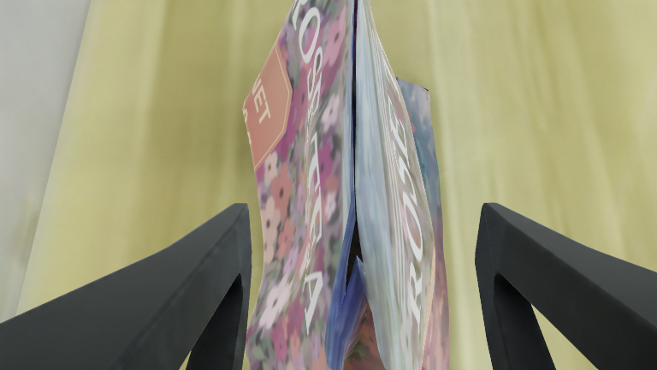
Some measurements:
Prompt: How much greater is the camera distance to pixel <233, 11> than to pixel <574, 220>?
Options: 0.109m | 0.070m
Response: 0.070m

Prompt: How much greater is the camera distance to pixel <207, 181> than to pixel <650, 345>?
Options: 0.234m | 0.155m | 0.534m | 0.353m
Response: 0.234m

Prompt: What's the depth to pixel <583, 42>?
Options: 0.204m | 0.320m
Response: 0.320m

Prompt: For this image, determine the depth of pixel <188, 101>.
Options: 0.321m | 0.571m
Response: 0.321m

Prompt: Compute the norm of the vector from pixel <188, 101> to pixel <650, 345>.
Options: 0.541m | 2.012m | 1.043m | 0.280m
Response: 0.280m

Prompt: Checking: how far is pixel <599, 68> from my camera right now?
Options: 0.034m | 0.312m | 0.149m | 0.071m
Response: 0.312m

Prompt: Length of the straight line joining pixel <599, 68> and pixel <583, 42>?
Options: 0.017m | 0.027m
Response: 0.017m

